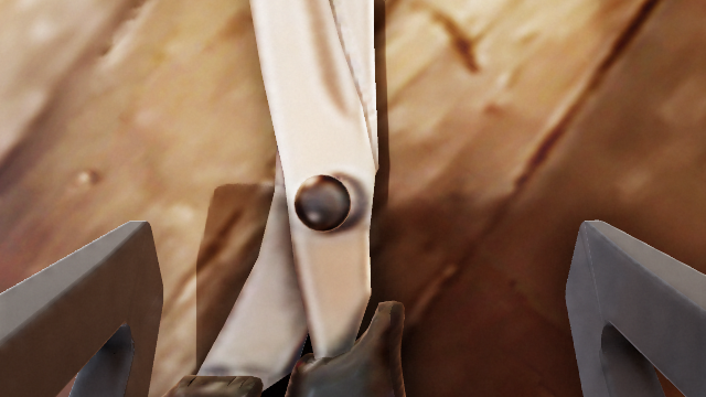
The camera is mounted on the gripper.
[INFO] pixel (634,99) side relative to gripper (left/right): Right.
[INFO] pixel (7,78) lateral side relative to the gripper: Left.
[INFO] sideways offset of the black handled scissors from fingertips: 1.0 cm left.
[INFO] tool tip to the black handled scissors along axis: 2.7 cm.
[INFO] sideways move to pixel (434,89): 1.2 cm right.
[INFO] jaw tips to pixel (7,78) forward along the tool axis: 3.3 cm.
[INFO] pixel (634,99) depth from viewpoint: 12.1 cm.
